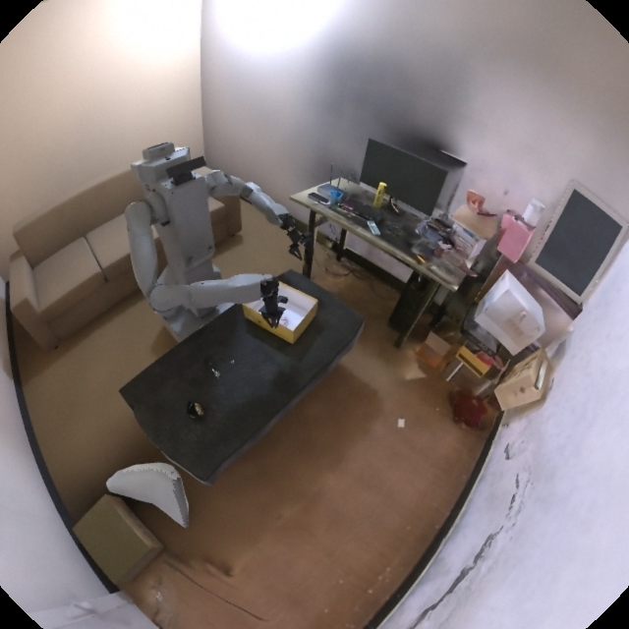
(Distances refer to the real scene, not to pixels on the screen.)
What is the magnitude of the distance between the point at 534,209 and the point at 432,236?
2.145ft

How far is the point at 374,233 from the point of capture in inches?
62.49

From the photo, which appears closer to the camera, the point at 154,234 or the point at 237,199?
the point at 154,234

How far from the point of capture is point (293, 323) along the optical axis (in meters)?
1.513

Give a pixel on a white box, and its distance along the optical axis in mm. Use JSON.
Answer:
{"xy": [515, 315], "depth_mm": 1352}

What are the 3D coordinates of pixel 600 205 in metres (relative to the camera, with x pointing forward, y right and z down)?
(0.948, 1.606, -0.611)

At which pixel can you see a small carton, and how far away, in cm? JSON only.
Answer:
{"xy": [442, 337], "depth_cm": 177.6}

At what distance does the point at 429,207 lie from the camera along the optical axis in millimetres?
1614

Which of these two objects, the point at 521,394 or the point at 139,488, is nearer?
the point at 139,488

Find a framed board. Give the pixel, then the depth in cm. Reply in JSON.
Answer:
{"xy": [598, 237], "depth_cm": 103.1}

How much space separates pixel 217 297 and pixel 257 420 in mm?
548

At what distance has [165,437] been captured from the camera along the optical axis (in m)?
1.044

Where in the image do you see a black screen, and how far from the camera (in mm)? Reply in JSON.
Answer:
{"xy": [406, 181], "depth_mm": 1616}

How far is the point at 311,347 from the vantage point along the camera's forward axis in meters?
1.433

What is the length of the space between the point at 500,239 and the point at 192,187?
171.0 centimetres

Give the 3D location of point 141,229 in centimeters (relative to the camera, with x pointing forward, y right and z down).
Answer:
(99.7, -71.6, -35.1)

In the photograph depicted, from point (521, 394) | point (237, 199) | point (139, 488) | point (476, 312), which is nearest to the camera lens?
point (139, 488)

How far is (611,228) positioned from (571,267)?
1.240 feet

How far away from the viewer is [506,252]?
142.3cm

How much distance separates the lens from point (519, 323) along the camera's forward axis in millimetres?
1355

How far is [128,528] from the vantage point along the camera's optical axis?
905mm
